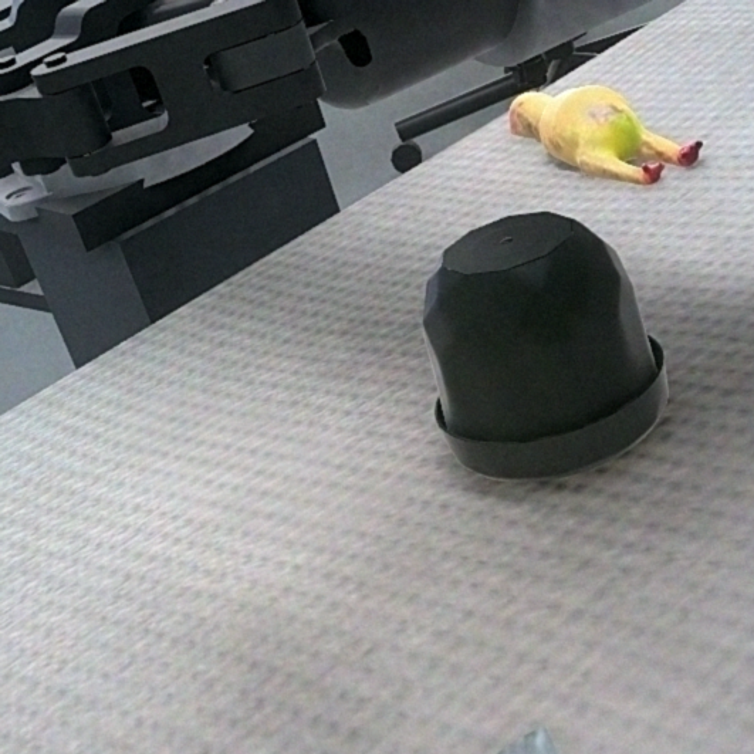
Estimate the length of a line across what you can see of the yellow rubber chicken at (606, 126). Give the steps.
True size ≈ 4.1 cm
Edge pixels: (582, 171), (622, 98)
Size in pixels = √((622 - 582)² + (171 - 98)²) = 83 px
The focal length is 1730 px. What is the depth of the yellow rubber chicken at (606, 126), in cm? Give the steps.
Depth = focal length × true size / size in pixels = 1730 × 4.1 / 83 = 85.5 cm
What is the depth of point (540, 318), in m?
0.55
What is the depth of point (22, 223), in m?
1.00
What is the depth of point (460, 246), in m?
0.59
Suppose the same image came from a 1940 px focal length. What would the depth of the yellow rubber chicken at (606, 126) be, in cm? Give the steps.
Depth = focal length × true size / size in pixels = 1940 × 4.1 / 83 = 95.8 cm
